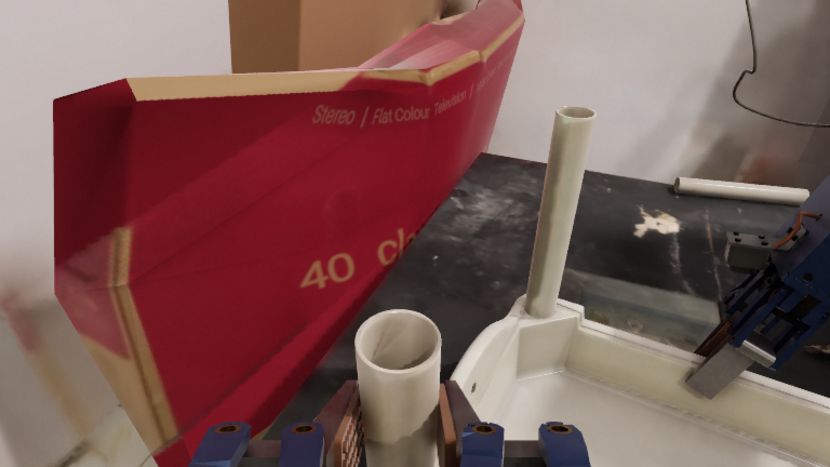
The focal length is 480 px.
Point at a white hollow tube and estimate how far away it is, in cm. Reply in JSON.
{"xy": [398, 364], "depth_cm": 17.1}
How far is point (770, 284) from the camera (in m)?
0.338
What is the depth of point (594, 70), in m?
1.178
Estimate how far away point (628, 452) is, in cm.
37.7
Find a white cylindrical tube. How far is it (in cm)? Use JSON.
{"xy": [794, 198], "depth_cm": 74.7}
